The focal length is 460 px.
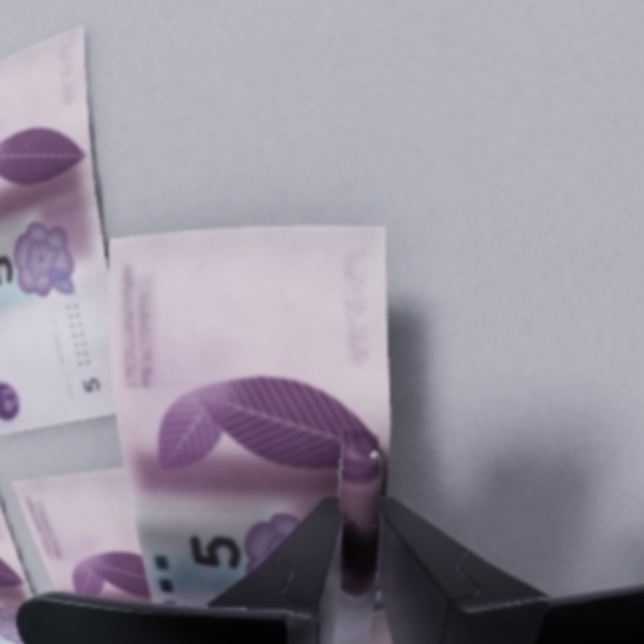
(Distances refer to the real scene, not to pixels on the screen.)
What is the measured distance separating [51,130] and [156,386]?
9.9cm

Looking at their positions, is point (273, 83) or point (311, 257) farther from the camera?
point (273, 83)

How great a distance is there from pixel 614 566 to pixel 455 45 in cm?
21.7

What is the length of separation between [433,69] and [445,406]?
0.111 m

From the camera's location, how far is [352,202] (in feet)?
0.452

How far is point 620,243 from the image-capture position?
0.467 feet

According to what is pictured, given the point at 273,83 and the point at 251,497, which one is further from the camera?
the point at 273,83

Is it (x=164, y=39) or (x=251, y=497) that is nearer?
(x=251, y=497)

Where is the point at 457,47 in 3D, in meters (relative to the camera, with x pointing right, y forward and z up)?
(0.043, 0.133, 0.094)

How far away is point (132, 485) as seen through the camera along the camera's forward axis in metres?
0.104

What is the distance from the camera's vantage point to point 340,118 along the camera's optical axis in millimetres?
135

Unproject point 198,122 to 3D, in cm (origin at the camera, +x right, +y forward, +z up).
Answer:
(-3.7, 13.3, 6.3)

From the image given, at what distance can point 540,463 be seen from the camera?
0.491ft

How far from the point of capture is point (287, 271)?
0.101 metres

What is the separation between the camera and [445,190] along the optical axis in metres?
0.139

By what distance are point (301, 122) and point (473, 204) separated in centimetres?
5.8

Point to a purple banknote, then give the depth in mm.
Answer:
(47, 307), 135 mm

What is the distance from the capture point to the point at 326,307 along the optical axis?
101 mm
